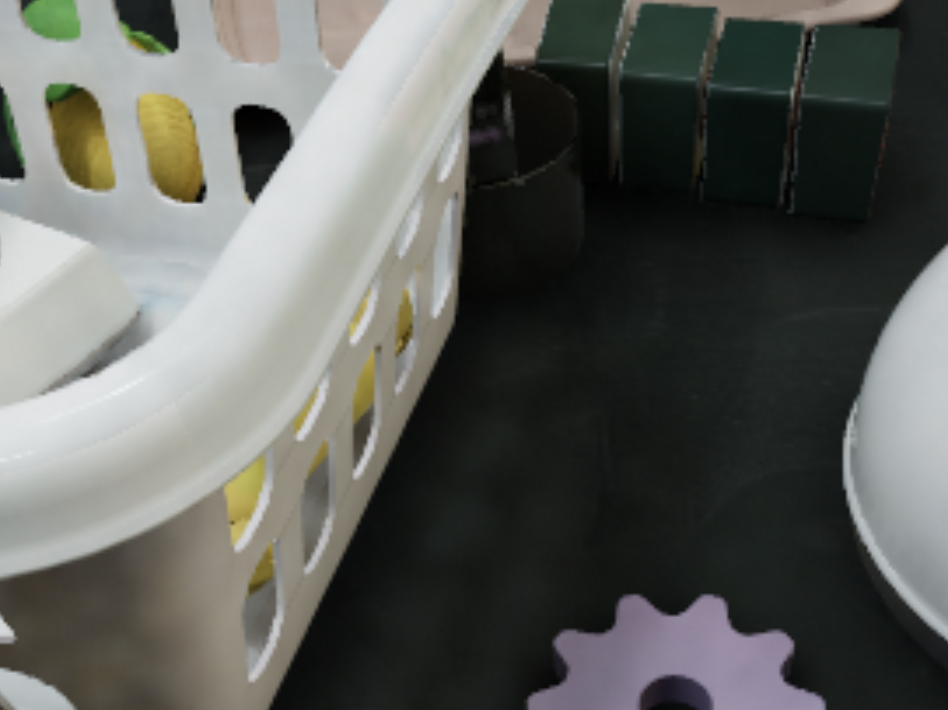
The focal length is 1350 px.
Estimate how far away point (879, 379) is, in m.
0.26
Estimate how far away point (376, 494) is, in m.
0.30
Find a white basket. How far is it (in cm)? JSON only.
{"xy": [103, 589], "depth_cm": 18.6}
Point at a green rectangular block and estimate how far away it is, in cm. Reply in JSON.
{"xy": [750, 99], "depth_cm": 33.4}
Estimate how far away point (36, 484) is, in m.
0.15
